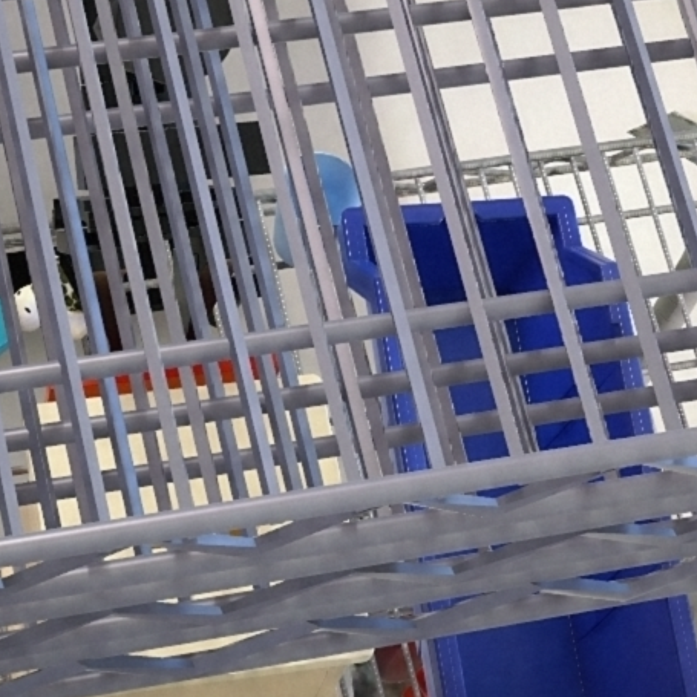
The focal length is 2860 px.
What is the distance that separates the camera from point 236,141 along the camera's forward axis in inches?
30.75

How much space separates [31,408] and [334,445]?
0.091 meters

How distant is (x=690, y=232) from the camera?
2.318 feet

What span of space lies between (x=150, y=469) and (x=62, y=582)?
7.8cm

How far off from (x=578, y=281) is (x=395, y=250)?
88.8 centimetres

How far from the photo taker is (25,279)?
7.782 ft

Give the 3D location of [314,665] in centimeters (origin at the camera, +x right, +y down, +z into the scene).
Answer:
(-1.6, 15.1, 135.8)

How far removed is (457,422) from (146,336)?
4.66 inches

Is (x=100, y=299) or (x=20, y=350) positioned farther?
(x=100, y=299)

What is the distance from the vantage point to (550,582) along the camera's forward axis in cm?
74.0

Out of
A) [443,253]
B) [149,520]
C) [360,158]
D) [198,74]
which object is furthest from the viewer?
[443,253]

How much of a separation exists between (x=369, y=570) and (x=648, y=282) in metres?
0.098

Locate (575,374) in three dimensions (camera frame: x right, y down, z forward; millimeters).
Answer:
(54, 6, 683)

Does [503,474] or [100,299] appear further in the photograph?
[100,299]

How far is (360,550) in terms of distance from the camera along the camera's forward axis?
691 millimetres

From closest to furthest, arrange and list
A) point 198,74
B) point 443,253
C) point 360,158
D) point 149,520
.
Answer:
point 149,520 < point 360,158 < point 198,74 < point 443,253

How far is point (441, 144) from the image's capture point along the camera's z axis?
74.7cm

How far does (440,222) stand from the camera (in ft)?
5.375

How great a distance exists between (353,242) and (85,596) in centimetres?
95.1

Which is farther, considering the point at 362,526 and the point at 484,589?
the point at 484,589

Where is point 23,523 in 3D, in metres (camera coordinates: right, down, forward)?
(-0.167, 0.090, 1.470)

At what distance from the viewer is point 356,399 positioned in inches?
28.05

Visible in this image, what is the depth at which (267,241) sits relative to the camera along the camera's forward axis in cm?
170.0
